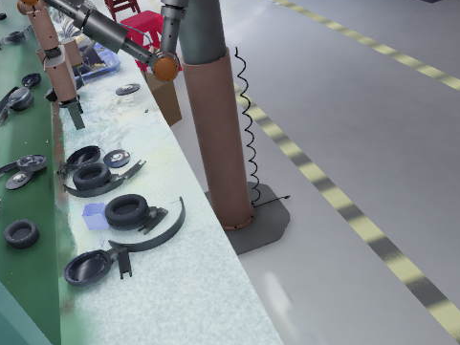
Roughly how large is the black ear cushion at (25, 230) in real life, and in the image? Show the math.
Real size ≈ 8.1 cm
Opposite edges: (7, 243), (36, 224)
Size in the image = √((36 - 7)² + (243 - 224)²) = 35 px
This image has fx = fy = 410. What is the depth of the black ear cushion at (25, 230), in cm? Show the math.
Distance from the camera = focal length × real size / size in the image = 410 × 8.1 / 35 = 94.9 cm
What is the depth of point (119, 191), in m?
1.09
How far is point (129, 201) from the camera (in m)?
0.97
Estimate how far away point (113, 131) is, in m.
1.34
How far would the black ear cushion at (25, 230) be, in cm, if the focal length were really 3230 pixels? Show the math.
Distance from the camera = focal length × real size / size in the image = 3230 × 8.1 / 35 = 747.5 cm
